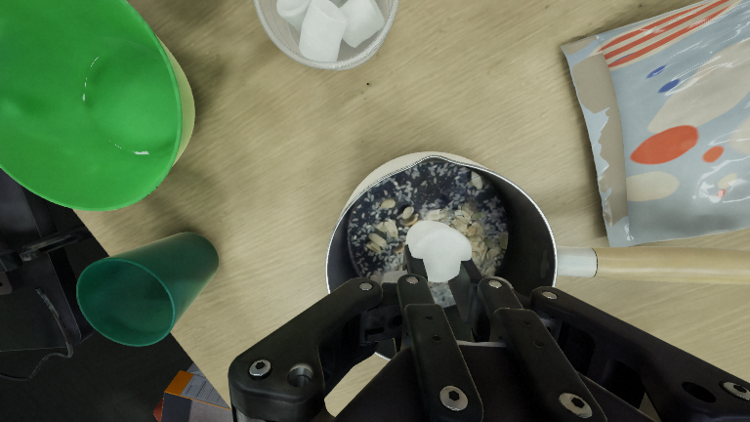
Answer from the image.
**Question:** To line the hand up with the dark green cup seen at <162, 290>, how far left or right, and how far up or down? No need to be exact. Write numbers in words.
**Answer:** left twenty-four centimetres and down eight centimetres

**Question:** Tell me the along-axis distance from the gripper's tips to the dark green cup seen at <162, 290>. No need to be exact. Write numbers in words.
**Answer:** eleven centimetres

